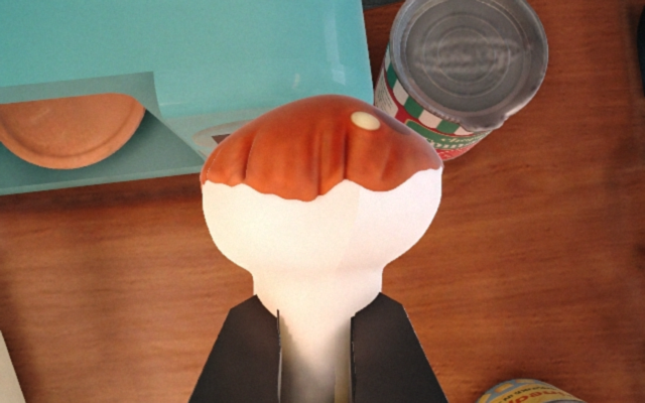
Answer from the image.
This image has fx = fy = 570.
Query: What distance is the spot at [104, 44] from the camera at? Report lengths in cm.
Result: 16.5
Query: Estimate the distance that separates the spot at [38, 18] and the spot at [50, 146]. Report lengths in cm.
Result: 13.2
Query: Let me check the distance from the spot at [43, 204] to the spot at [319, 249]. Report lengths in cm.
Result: 25.9
